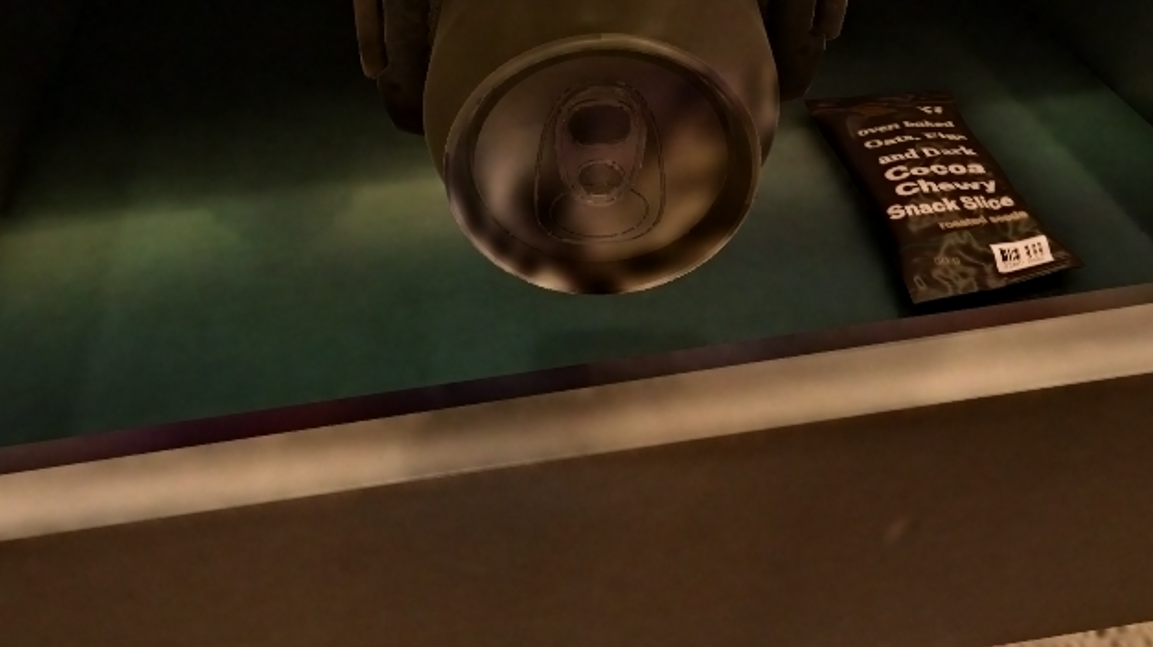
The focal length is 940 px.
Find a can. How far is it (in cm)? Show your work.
Position in the image: (556, 79)
Endpoints: (423, 98), (779, 98)
Size in pixels = 779 − 423 = 356 px
Real size ≈ 6.3 cm
Distance = focal length × real size / size in pixels = 940 × 6.3 / 356 = 16.6 cm
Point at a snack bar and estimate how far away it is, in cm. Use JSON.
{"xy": [924, 215], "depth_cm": 35.8}
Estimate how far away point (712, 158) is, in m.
0.163
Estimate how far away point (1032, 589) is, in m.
0.263
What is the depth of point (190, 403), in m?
0.334
